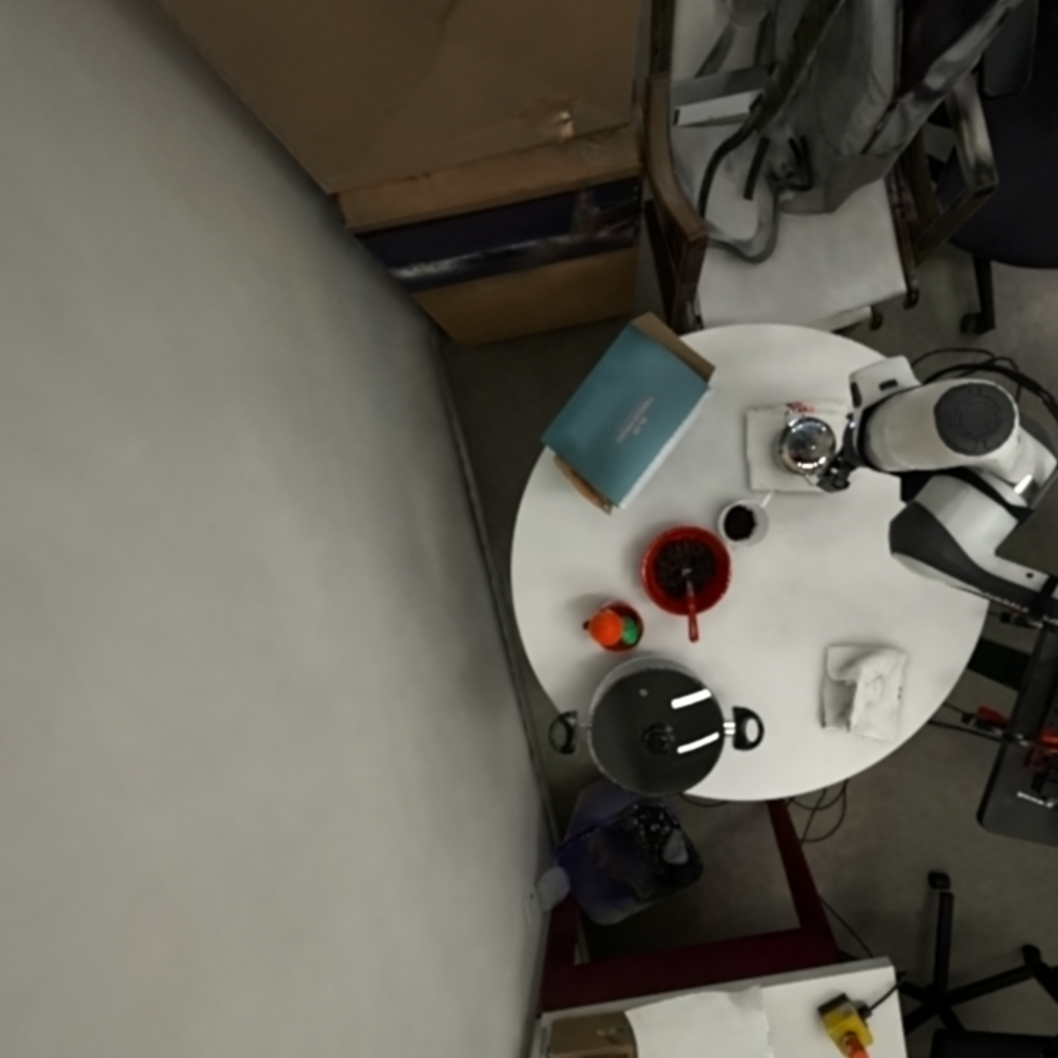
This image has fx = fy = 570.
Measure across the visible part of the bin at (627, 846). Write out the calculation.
True span ~ 44.7 cm
Edge pixels: (535, 886), (678, 814)
Apparent span = sqrt((678 - 535)**2 + (886 - 814)**2) = 160 px
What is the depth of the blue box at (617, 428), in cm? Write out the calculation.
True span ~ 26.7 cm
Edge pixels: (574, 485), (684, 342)
Apparent span = sqrt((684 - 574)**2 + (485 - 342)**2) = 180 px
Depth = focal length * true span / apparent span = 570 * 26.7 / 180 = 84.5 cm
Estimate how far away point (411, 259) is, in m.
1.127
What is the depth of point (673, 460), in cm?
104.6
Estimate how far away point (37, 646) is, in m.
0.413
